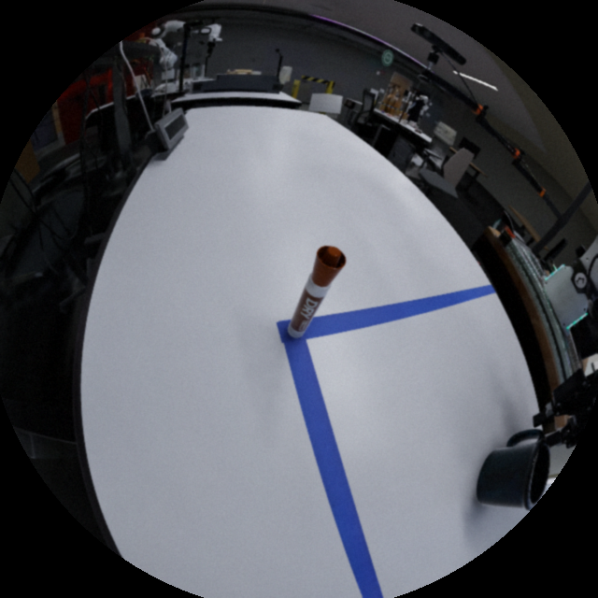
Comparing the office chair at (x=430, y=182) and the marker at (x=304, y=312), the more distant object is the office chair.
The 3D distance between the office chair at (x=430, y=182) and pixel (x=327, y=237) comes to 187.1 cm.
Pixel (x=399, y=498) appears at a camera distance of 14.3 cm.
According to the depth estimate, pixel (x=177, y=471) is 12.8 cm from the camera.
